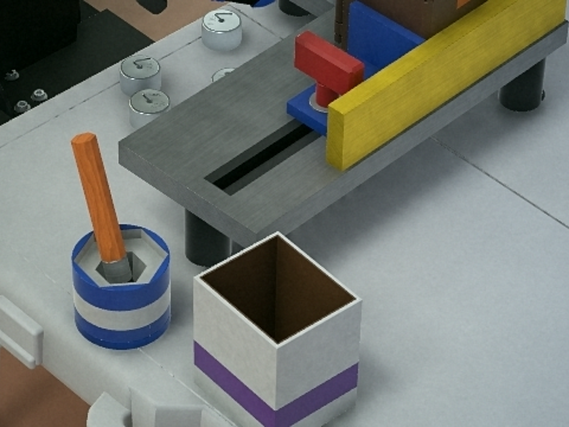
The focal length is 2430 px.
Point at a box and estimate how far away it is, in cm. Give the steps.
Position in the image: (269, 314)
Edges: (193, 329), (360, 329)
Span in pixels = 360 - 193 = 167 px
Real span ≈ 8.7 cm
Distance = focal length · real span / span in pixels = 2430 · 8.7 / 167 = 126.6 cm
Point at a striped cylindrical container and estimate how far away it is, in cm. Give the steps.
Position in the image: (116, 320)
Edges: (73, 287), (170, 287)
Span in pixels = 170 - 73 = 97 px
Real span ≈ 5.1 cm
Distance = focal length · real span / span in pixels = 2430 · 5.1 / 97 = 127.8 cm
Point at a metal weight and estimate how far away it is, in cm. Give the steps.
Position in the image: (222, 24)
Edges: (221, 9), (221, 51)
Span in pixels = 51 - 9 = 42 px
Real span ≈ 2.7 cm
Distance = focal length · real span / span in pixels = 2430 · 2.7 / 42 = 156.2 cm
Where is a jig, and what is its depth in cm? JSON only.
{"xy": [263, 125], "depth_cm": 134.3}
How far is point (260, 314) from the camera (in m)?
1.278
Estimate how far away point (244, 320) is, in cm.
120.3
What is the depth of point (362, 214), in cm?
138.0
